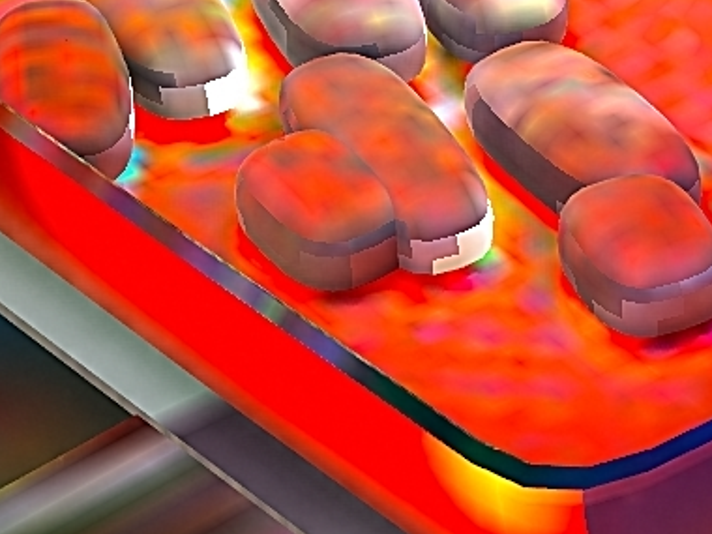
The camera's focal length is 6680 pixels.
Give the depth of pixel column 428, row 143 relative to the camera. Answer in cm. Roughly is fine.
=> 50 centimeters
How far is pixel column 694, row 2 from where the picture was taken in cm? Roughly is fine.
=> 53 centimeters
What's the length of the vector from pixel column 692, row 195 to pixel column 694, row 2 in cm? Roughly is fine.
=> 3 centimeters
How far off is pixel column 428, row 143 from pixel column 493, row 516 in cm? Roughly is fine.
=> 5 centimeters
